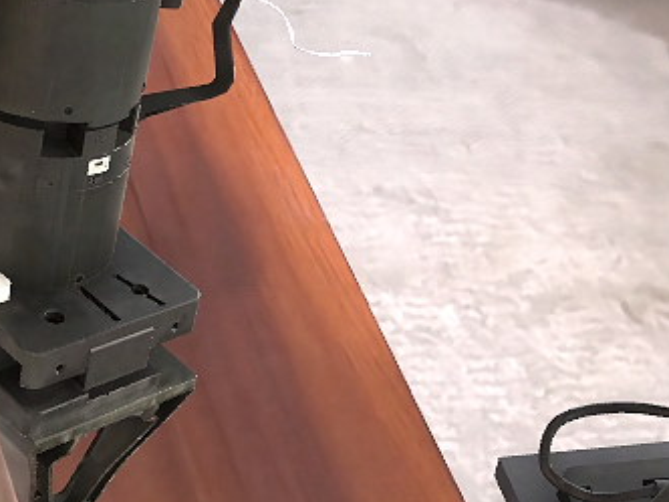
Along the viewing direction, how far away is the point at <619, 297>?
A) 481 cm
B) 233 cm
B
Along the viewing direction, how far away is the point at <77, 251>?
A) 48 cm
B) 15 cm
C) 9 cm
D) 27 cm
A
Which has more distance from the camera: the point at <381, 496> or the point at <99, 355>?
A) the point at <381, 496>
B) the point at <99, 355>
A
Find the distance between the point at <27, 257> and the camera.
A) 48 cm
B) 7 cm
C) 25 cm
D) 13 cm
A
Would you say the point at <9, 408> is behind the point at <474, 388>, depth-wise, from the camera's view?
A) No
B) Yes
A
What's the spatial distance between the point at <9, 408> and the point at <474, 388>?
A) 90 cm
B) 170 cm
B
